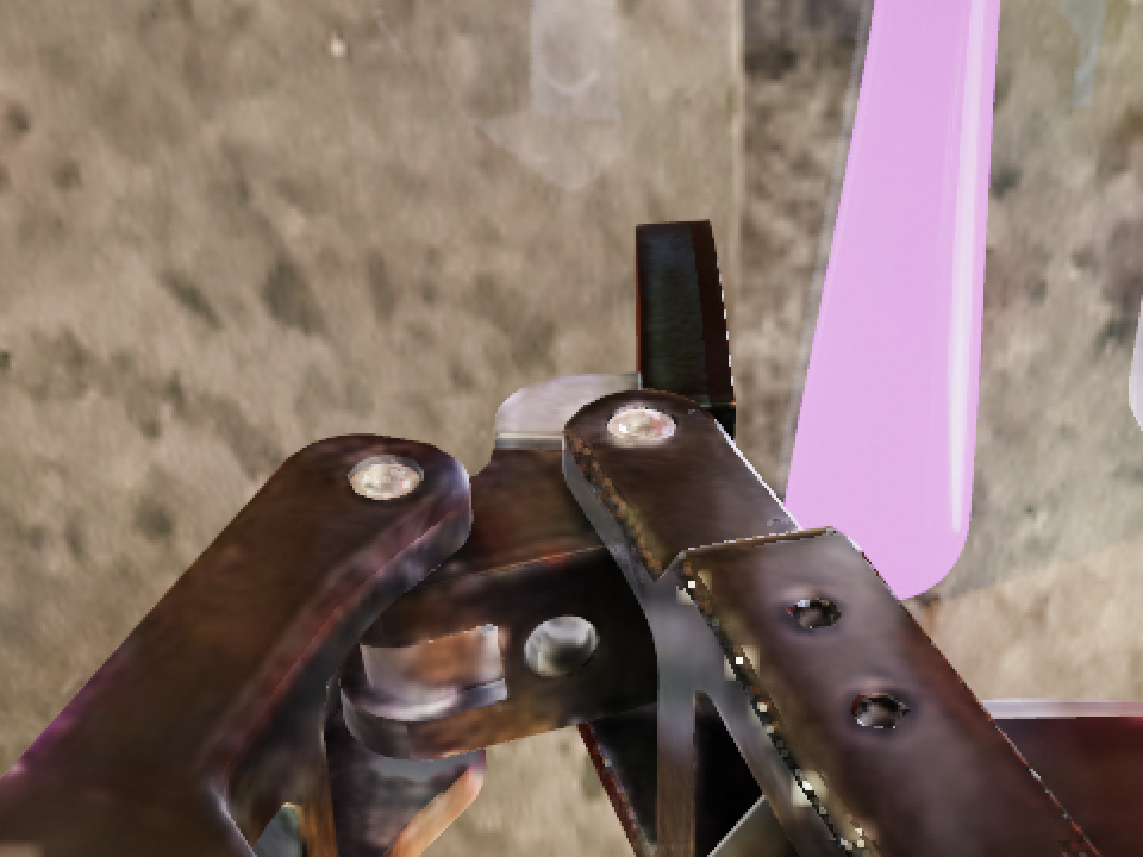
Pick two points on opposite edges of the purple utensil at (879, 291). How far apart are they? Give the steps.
Physical size ≈ 1.8 cm
Edge pixels: (824, 284), (983, 304)
Size in the image = √((983 - 824)² + (304 - 284)²) = 160 px
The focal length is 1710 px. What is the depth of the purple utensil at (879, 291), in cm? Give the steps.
Distance from the camera = focal length × physical size / size in the image = 1710 × 1.8 / 160 = 19.2 cm
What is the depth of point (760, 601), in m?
0.096
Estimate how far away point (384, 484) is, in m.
0.116
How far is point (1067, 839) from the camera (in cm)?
8.0
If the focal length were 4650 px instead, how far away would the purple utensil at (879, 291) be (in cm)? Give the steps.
Distance from the camera = focal length × physical size / size in the image = 4650 × 1.8 / 160 = 52.3 cm
